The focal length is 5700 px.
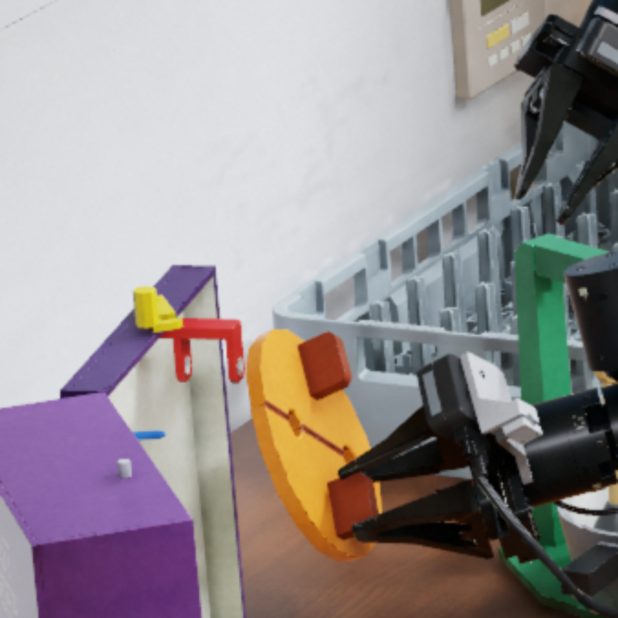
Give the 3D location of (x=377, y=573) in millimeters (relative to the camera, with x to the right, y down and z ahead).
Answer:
(44, 170, 3668)

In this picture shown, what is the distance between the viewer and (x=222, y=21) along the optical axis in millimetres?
3875

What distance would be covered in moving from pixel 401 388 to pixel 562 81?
1.556ft

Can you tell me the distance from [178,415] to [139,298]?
0.148m

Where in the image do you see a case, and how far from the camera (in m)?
(79, 606), 3.079 m

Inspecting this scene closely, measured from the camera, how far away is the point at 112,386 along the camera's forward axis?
3.300m

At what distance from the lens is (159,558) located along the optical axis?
121.36 inches

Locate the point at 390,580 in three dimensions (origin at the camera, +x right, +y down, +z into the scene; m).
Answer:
(0.052, 0.174, 3.654)

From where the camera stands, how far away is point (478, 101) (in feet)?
13.832

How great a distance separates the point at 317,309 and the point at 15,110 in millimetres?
354

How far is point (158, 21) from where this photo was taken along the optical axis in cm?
380.1

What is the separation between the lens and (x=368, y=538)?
3.273m

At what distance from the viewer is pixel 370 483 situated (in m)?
3.282

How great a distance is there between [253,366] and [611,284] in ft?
0.695

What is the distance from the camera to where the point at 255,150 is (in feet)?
12.899
